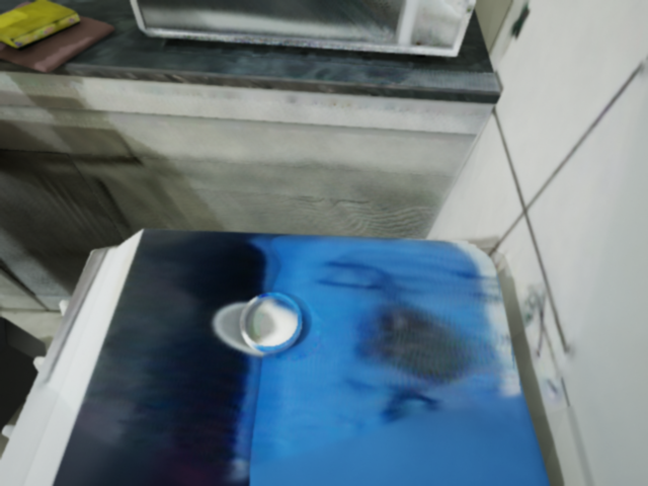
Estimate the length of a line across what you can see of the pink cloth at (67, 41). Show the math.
Real size ≈ 16.0 cm
Edges: (12, 61), (113, 26)
Size in pixels = √((113 − 12)² + (61 − 26)²) = 107 px
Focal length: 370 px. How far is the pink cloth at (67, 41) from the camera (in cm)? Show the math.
Distance from the camera = focal length × real size / size in pixels = 370 × 16.0 / 107 = 55.3 cm
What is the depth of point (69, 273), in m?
1.131
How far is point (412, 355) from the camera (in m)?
0.382
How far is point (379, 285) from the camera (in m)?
0.431
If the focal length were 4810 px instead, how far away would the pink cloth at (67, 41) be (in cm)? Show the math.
Distance from the camera = focal length × real size / size in pixels = 4810 × 16.0 / 107 = 719.3 cm
